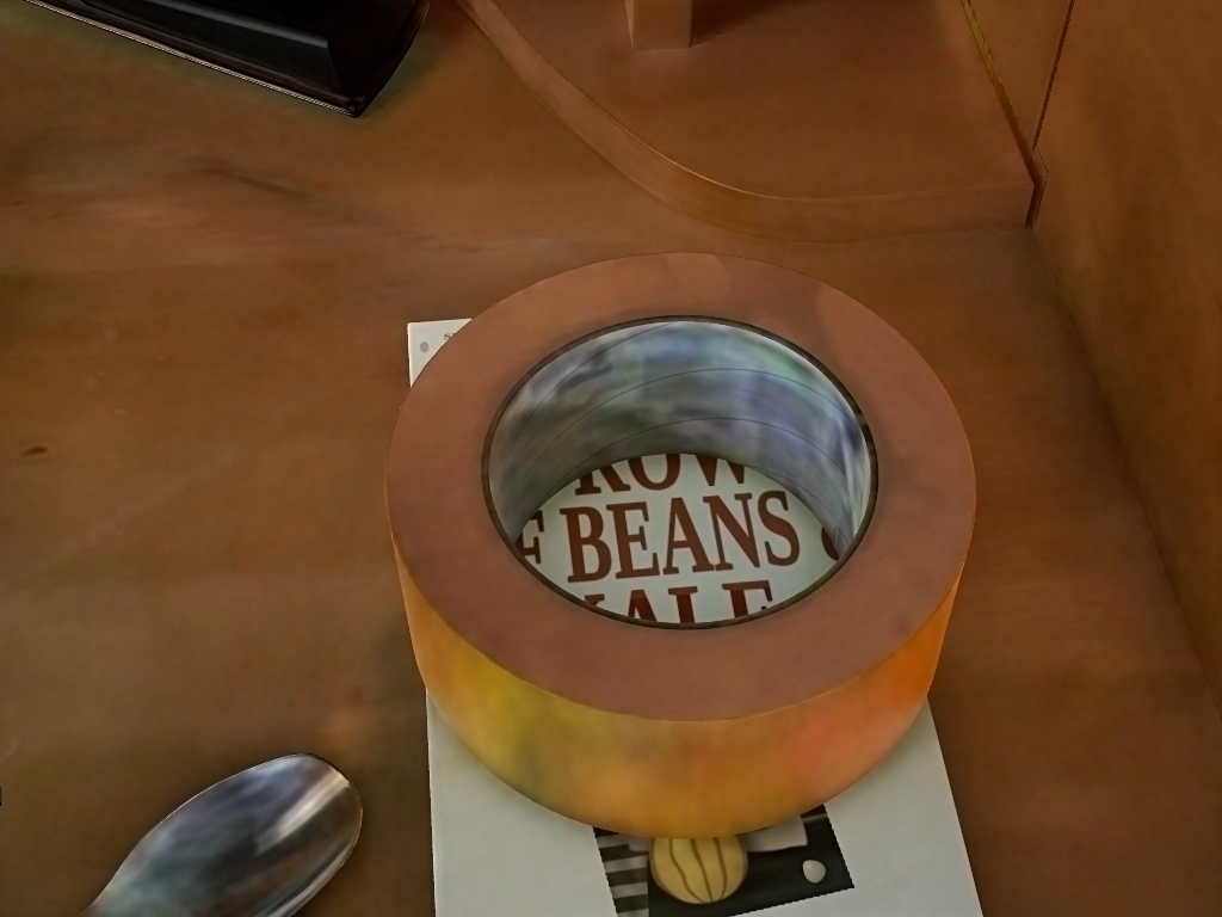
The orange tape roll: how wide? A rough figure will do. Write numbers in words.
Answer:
Eleven centimetres.
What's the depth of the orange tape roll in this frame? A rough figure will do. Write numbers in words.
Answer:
Thirty centimetres.
